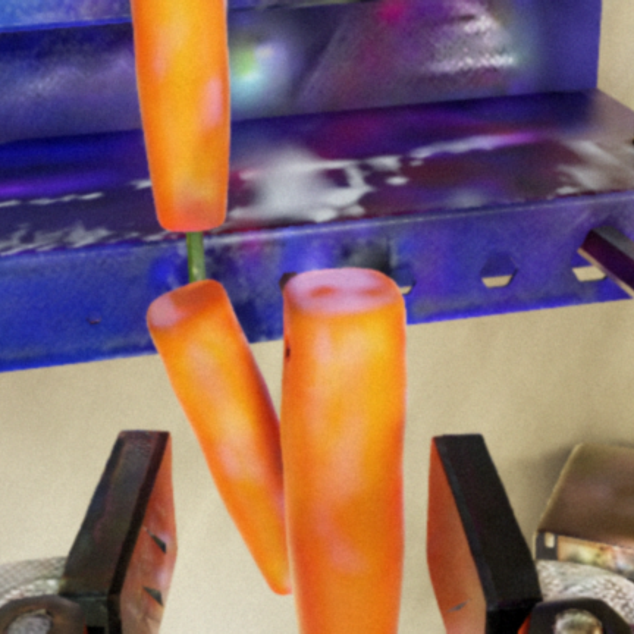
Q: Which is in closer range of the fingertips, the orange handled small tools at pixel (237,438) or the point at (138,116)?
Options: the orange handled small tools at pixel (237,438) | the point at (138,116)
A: the orange handled small tools at pixel (237,438)
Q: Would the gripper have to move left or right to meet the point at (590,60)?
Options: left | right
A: right
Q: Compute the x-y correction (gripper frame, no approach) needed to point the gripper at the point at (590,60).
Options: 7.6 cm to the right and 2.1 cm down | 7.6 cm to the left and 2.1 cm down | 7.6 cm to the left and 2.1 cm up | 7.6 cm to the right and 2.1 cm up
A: 7.6 cm to the right and 2.1 cm up
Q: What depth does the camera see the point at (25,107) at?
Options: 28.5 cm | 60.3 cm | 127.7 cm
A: 28.5 cm
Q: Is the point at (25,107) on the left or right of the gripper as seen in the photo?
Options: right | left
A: left
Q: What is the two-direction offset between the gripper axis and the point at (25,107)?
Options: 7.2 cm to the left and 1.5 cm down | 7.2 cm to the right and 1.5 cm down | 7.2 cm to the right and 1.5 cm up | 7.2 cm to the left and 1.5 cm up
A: 7.2 cm to the left and 1.5 cm up
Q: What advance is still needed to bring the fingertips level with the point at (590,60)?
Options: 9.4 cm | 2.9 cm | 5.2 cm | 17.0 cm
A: 17.0 cm
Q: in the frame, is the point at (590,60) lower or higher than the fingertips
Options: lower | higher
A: higher
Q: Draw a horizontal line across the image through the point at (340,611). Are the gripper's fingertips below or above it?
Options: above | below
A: above
